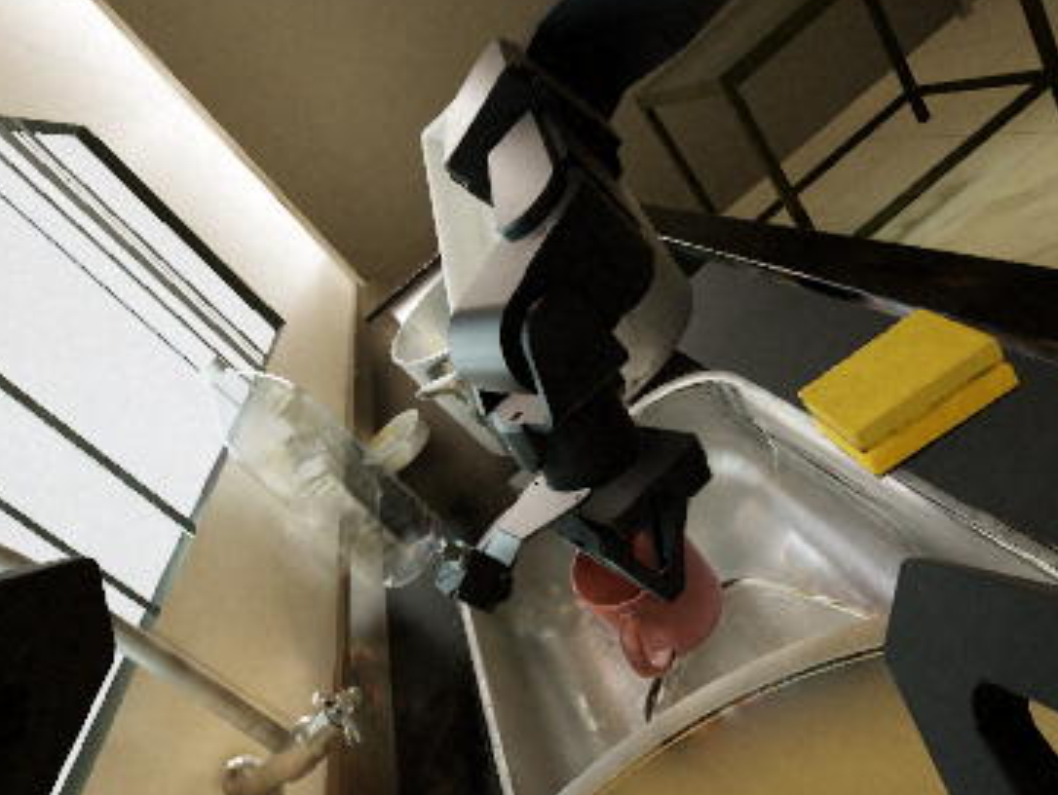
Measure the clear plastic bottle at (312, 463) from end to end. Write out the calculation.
Physical size: about 30.6 cm
Endpoints: (216, 379), (429, 566)
Size in pixels = sqrt((429 - 216)^2 + (566 - 379)^2) = 283 px
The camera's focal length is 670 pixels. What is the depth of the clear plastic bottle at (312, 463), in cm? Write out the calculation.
Distance = focal length * physical size / size in pixels = 670 * 30.6 / 283 = 72.4 cm
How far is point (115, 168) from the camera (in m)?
1.234
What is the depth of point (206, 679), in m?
0.417
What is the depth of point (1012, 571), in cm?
39.7
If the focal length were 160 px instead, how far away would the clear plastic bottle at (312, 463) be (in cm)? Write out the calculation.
Distance = focal length * physical size / size in pixels = 160 * 30.6 / 283 = 17.3 cm
